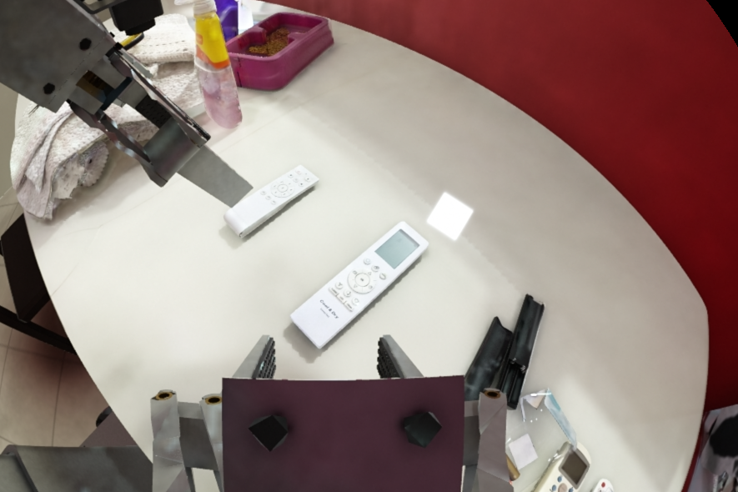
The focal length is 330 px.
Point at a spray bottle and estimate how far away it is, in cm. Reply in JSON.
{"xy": [228, 110], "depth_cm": 46.2}
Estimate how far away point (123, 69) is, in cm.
10.2
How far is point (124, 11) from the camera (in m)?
0.095
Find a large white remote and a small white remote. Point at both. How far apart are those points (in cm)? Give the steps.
Large white remote: pixel (318, 311), depth: about 36.4 cm
Small white remote: pixel (244, 215), depth: about 41.1 cm
Difference in the image plane: about 15.3 cm
Depth difference = 41.1 - 36.4 = 4.7 cm
Straight-line distance = sqrt(difference in the image plane^2 + depth difference^2) = sqrt(15.3^2 + 4.7^2) = 16.0 cm
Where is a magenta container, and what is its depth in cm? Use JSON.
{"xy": [262, 67], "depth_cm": 49.9}
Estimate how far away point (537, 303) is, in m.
0.377
